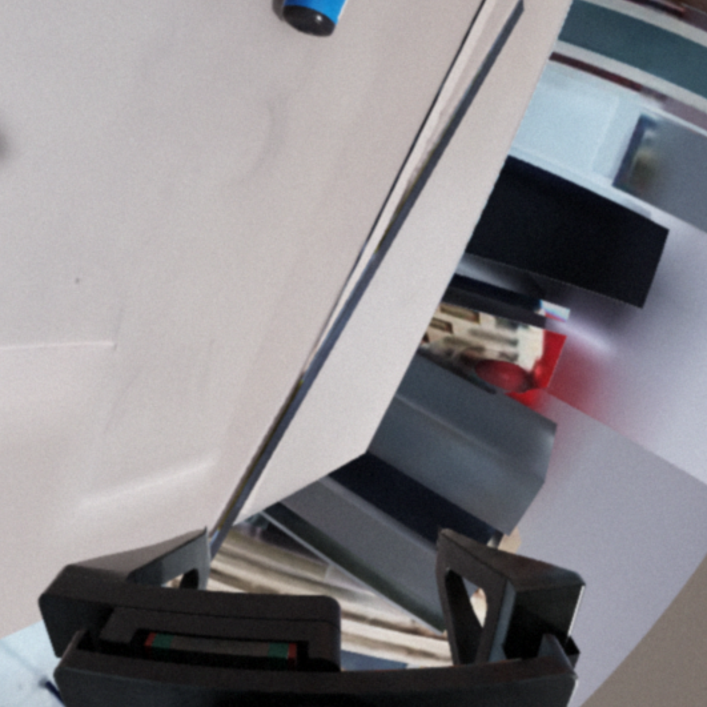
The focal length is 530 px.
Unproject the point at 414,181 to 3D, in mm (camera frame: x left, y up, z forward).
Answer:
(-83, 229, 680)

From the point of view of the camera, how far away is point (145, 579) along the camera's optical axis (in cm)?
11.8

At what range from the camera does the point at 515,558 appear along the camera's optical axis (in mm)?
132

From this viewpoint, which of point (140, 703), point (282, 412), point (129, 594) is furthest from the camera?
point (282, 412)

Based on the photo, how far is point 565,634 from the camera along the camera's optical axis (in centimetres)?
11.1

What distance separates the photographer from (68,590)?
97 mm

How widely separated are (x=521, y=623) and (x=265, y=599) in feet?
0.20

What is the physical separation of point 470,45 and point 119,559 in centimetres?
72.0

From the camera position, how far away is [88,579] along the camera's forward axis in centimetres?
10.2

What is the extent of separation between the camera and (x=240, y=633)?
0.09 meters

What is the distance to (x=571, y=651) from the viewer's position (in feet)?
0.36

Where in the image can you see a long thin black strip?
(245, 486)

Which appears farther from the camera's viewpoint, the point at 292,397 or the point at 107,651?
the point at 292,397

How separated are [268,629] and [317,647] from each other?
1.1cm

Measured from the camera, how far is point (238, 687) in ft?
0.26

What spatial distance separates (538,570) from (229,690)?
0.08 m

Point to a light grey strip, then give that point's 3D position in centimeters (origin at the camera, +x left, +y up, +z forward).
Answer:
(479, 15), at (-17.5, 45.1, 59.9)

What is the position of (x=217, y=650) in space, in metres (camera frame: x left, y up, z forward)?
(0.025, -0.056, 0.086)

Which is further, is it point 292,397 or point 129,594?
point 292,397
